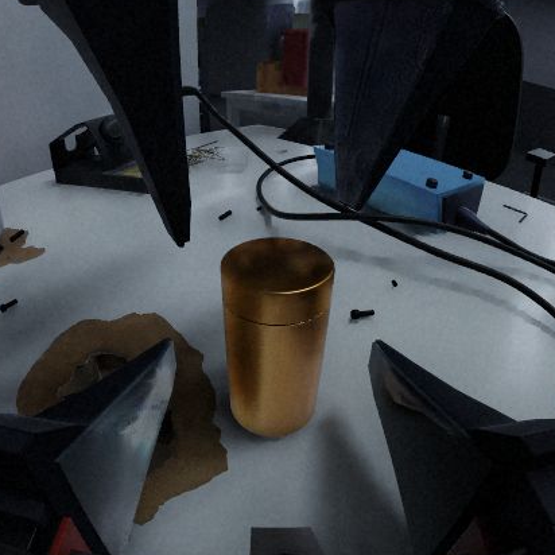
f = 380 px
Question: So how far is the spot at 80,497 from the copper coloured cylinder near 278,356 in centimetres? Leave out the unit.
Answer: 6.5

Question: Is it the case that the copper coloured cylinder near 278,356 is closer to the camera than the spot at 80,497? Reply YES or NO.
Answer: NO.

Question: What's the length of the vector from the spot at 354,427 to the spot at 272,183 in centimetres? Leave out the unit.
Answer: 28.7

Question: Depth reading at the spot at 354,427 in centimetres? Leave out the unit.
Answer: 13.4

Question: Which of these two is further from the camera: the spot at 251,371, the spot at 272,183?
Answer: spot at 272,183

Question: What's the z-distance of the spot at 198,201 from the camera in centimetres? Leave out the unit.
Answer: 33.0

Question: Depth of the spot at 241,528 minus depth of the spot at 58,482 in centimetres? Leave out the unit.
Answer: 4.4

